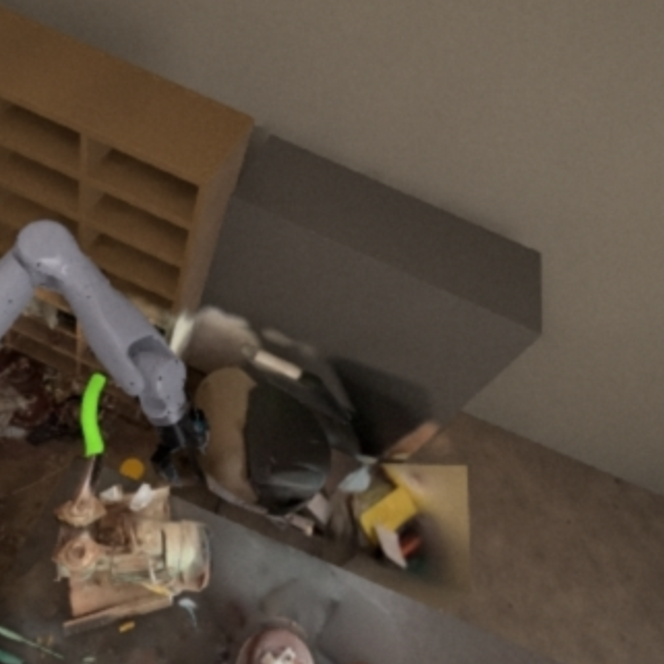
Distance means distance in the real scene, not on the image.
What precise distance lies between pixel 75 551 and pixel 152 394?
14.67 inches

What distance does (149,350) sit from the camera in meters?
1.044

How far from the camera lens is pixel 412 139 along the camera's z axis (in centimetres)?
184.3

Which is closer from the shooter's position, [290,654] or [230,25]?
[290,654]

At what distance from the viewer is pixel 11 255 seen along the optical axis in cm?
95.8

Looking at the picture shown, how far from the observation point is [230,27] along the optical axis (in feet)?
5.443

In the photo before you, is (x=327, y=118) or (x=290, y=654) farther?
(x=327, y=118)

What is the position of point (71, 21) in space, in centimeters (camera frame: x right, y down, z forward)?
(-89.6, -107.8, 173.4)

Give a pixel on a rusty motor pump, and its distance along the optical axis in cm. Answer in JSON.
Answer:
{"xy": [141, 571], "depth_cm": 115.7}

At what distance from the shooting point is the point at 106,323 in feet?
3.146

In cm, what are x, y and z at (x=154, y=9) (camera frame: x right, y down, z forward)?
(-57.6, -105.4, 165.4)

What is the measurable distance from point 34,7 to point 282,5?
0.894 m

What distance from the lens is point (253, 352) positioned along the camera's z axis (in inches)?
70.84

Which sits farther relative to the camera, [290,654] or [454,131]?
[454,131]

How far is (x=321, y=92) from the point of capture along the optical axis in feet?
5.810

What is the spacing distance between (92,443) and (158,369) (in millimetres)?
281

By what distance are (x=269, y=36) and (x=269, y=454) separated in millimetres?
1316

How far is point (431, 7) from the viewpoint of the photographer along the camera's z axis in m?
1.521
